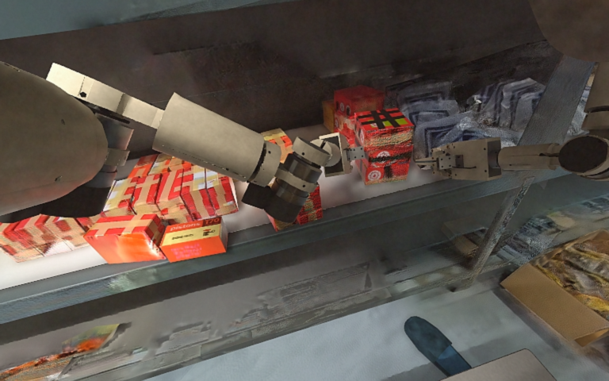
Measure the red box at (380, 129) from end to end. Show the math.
True size ≈ 15.6 cm
Edges: (354, 132), (414, 126)
Size in the image = sqrt((414 - 354)^2 + (132 - 126)^2) = 60 px
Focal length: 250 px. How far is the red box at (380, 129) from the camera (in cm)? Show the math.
Depth = focal length * true size / size in the image = 250 * 15.6 / 60 = 65.0 cm
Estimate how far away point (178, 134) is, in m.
0.27
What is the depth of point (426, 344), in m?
0.87
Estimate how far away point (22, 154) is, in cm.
12.6
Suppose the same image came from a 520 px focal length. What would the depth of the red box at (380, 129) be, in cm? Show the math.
Depth = focal length * true size / size in the image = 520 * 15.6 / 60 = 135.2 cm
